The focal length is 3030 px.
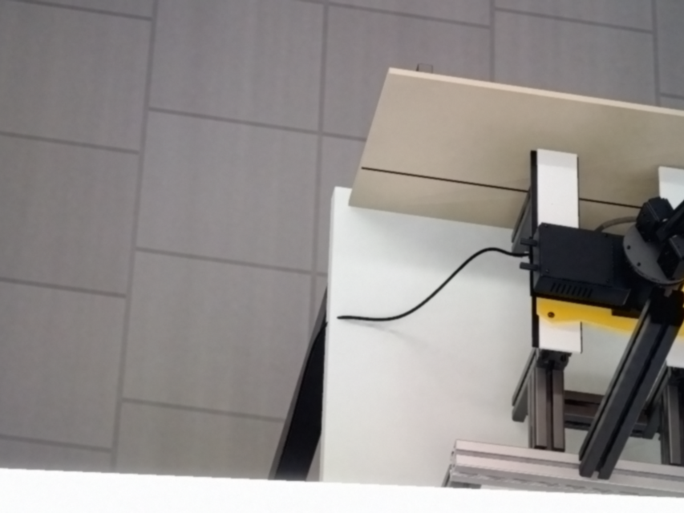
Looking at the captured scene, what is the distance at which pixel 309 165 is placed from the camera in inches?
205.22

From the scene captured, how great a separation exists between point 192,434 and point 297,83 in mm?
776

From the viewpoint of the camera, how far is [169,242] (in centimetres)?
505.7

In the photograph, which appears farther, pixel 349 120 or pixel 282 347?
pixel 349 120

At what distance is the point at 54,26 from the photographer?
529.5 cm

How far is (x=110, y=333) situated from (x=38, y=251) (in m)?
0.197

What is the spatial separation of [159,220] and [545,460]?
1.417 meters

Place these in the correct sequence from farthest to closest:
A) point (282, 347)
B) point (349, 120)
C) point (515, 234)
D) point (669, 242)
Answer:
point (349, 120) → point (282, 347) → point (515, 234) → point (669, 242)

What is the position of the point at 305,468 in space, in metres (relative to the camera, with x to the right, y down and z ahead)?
(-0.055, 0.322, 4.612)

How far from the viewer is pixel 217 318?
16.344 ft

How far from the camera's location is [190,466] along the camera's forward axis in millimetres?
4799

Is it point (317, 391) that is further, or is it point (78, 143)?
point (78, 143)

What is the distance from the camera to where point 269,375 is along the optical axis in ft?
16.182

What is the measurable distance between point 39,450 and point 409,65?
1.080 meters

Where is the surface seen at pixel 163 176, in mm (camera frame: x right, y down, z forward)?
(-301, -135, 5139)

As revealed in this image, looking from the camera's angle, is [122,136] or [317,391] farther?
[122,136]

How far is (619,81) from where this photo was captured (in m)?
5.464

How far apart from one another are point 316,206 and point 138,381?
49.4 centimetres

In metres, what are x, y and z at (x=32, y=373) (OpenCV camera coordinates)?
(-0.495, 0.186, 4.849)

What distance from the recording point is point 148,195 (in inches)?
201.14

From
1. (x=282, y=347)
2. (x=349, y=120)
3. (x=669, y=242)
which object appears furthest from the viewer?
(x=349, y=120)

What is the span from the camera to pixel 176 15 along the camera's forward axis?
5.362 m

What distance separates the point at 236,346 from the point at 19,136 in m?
0.542
